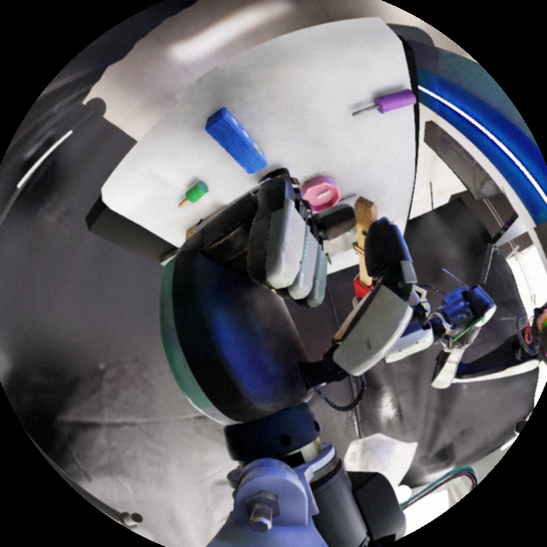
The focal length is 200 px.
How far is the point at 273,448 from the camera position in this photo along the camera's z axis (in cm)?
5.6

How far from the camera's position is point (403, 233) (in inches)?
15.96

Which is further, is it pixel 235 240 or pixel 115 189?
pixel 115 189

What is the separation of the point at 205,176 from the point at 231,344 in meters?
0.213

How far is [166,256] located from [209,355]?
1.083 ft

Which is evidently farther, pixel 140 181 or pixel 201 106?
pixel 140 181

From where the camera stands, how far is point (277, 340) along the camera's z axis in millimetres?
99

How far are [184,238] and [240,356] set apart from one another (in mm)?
292

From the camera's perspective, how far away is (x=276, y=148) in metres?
0.196

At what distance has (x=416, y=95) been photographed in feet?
0.412

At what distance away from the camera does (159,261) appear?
1.179 feet

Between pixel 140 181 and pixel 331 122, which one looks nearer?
pixel 331 122

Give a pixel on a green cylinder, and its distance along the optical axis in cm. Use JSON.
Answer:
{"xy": [196, 192], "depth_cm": 21.2}

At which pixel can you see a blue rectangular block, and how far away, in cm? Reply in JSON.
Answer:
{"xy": [218, 124], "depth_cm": 13.6}

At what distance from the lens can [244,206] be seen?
88mm

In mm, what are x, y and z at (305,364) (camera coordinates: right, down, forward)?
(18, 52, 107)

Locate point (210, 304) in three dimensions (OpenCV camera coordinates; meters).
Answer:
(-0.024, 0.012, 0.075)

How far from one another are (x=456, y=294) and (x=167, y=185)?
478 mm

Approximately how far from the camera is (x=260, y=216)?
7.8cm
